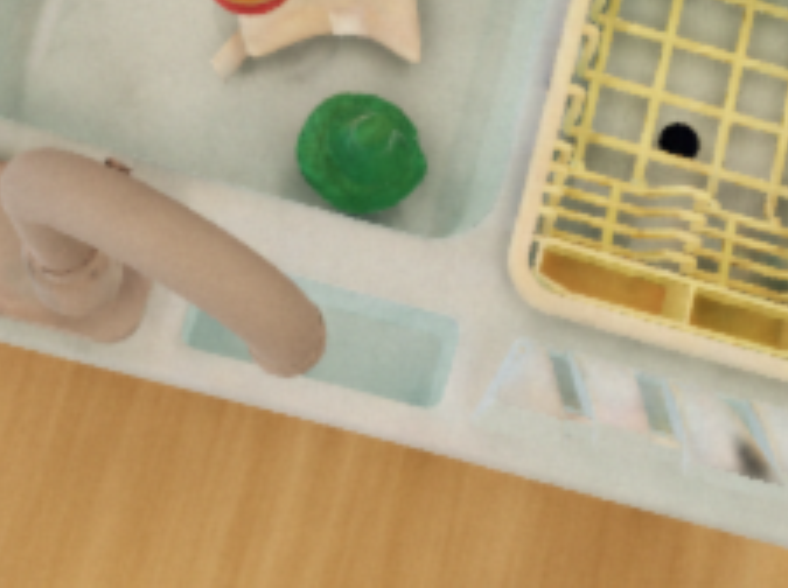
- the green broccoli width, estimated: 49 millimeters
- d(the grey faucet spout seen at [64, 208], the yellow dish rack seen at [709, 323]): 306 millimeters
